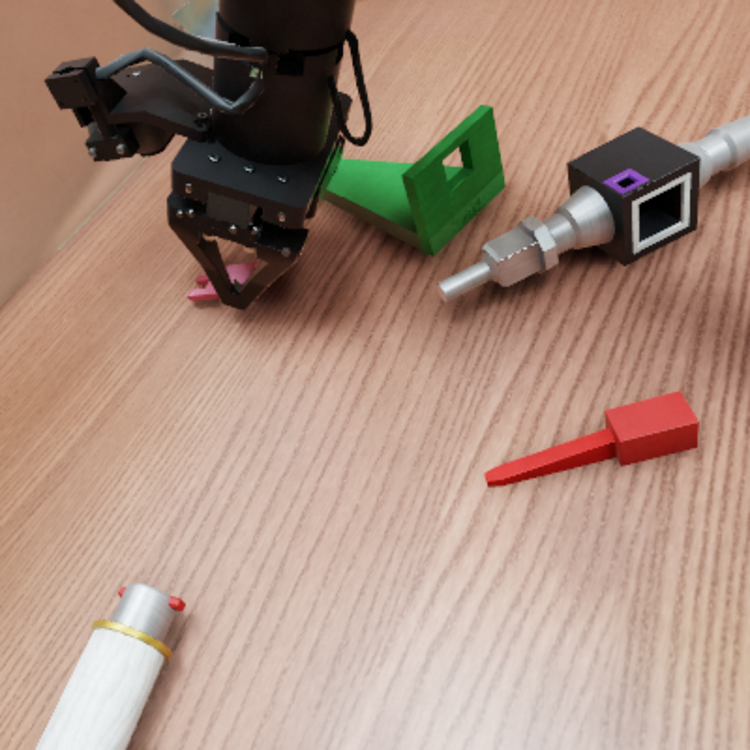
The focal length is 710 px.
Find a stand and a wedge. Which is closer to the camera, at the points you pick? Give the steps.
Stand: at (402, 195), depth ≈ 42.3 cm
Wedge: at (655, 430), depth ≈ 25.7 cm
Compare the depths: 25.7 < 42.3
Closer: wedge
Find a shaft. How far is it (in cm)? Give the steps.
Pixel: (660, 201)
Edge pixels: (607, 142), (659, 248)
Apparent size = √((659 − 607)² + (248 − 142)²) = 118 px
Physical size ≈ 5.7 cm
Depth = focal length × physical size / apparent size = 710 × 5.7 / 118 = 34.3 cm
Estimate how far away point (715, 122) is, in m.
0.392
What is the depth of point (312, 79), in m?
0.300
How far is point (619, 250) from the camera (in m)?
0.336
